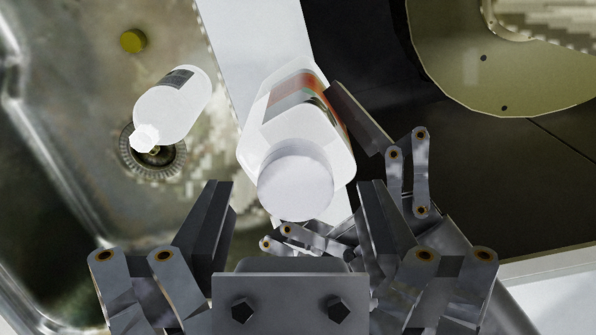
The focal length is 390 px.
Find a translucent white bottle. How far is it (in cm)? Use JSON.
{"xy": [166, 97], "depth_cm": 42.6}
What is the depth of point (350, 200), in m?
0.807
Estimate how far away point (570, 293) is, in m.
0.504
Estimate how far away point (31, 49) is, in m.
0.548
